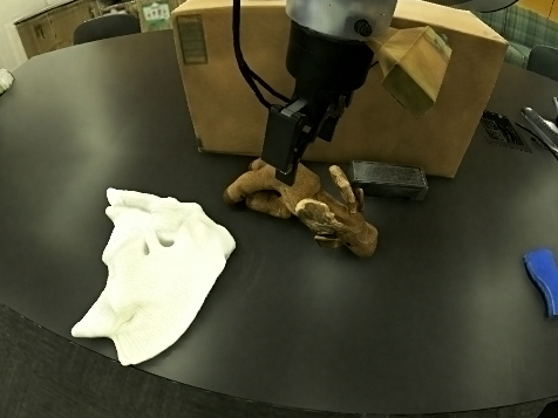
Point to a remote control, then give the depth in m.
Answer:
(536, 120), 0.616 m

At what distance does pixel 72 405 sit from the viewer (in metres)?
0.78

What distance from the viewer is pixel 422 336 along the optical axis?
31.8 centimetres

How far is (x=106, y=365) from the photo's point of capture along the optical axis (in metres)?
0.90

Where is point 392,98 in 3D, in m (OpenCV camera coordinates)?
(0.161, -0.157, 0.397)

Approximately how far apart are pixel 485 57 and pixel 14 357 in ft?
5.73

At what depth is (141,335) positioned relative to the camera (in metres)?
0.31

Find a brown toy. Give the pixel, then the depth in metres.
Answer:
(317, 210), 0.352 metres

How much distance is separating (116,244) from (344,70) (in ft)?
1.16

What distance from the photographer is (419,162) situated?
47.4 cm

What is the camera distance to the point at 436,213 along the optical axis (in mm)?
439

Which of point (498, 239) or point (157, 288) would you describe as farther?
point (498, 239)

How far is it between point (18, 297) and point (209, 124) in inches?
16.99

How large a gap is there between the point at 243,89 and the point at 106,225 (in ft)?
0.99

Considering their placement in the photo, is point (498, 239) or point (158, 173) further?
point (158, 173)

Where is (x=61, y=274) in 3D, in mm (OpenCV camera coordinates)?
(-331, 101, 377)

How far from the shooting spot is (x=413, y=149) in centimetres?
45.7

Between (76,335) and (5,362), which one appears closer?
(76,335)

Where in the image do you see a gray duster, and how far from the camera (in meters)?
(371, 176), 0.451 meters

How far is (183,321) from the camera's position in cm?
32.7
